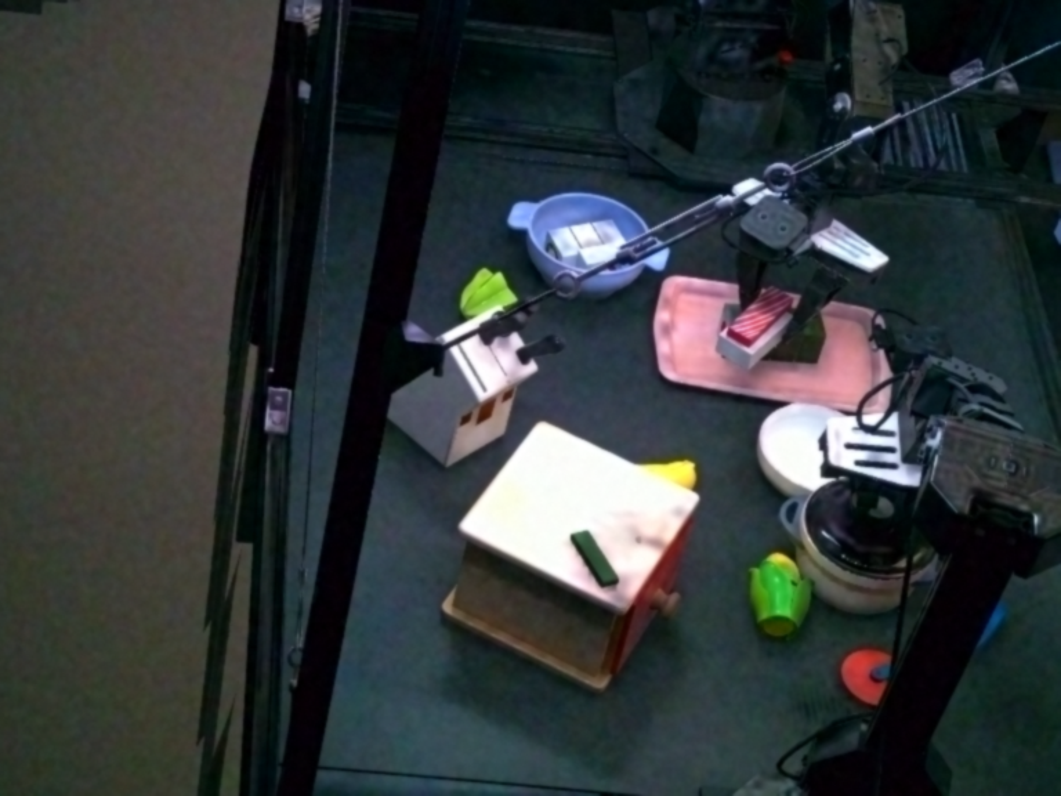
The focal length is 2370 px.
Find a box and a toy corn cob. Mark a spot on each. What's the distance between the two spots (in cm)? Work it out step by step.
Box: at (551, 619), depth ≈ 188.9 cm
Toy corn cob: at (768, 593), depth ≈ 197.4 cm
Offset in the image plane ≈ 18.2 cm
Depth offset = 197.4 - 188.9 = 8.5 cm
Distance = √(offset in the image plane² + depth offset²) = √(18.2² + 8.5²) = 20.1 cm
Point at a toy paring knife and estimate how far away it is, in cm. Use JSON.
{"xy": [528, 353], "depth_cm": 199.9}
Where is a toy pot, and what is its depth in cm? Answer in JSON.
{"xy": [848, 599], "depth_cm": 199.9}
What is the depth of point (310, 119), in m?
1.829
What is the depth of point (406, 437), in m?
2.082
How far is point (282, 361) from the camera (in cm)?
200.5
